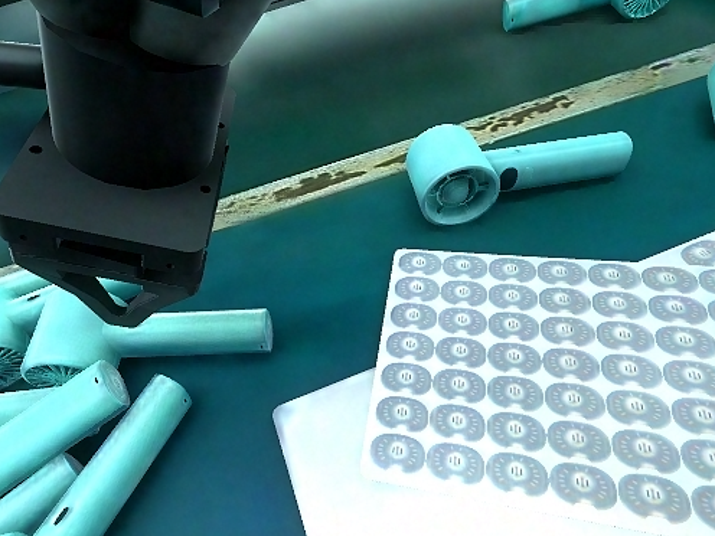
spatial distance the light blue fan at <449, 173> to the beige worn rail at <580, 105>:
18.3 cm
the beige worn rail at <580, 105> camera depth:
42.3 cm
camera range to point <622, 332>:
28.6 cm
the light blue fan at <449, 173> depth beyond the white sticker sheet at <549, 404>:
5.2 cm
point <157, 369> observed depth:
30.6 cm
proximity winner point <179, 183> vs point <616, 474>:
point <179, 183>
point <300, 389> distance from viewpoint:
28.8 cm
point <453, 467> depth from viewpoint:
24.7 cm
